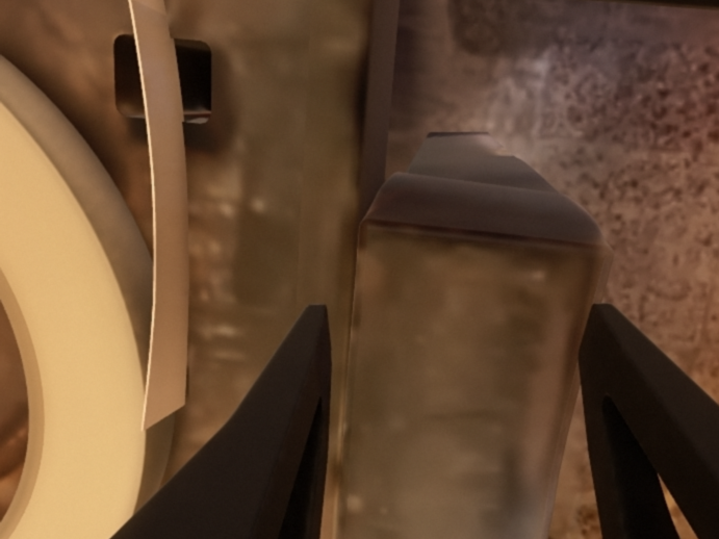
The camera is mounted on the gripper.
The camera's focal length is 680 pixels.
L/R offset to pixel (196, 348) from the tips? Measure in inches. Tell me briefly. Around 2.7 inches left.
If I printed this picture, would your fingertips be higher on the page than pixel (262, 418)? Yes.
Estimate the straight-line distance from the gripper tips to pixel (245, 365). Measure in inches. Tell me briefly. About 3.9 inches straight-line.
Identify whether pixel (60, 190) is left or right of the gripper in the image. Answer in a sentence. Pretty sure it's left.
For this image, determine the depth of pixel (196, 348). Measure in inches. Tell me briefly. Close to 7.7 inches.
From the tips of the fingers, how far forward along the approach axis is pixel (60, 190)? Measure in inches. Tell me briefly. About 2.1 inches, forward only.
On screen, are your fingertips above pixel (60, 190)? No.
